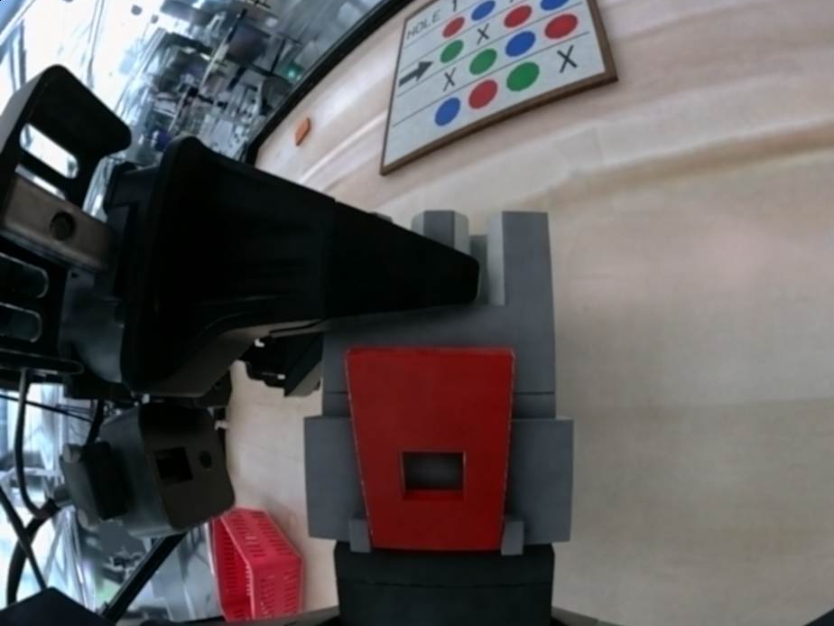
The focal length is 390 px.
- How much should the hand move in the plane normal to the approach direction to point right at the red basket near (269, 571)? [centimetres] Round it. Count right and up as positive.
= (-15, -8)
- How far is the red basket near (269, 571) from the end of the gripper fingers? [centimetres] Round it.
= 23
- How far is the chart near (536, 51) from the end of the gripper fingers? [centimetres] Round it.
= 27
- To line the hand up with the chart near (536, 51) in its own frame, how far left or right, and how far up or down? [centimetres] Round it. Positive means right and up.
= (5, 26)
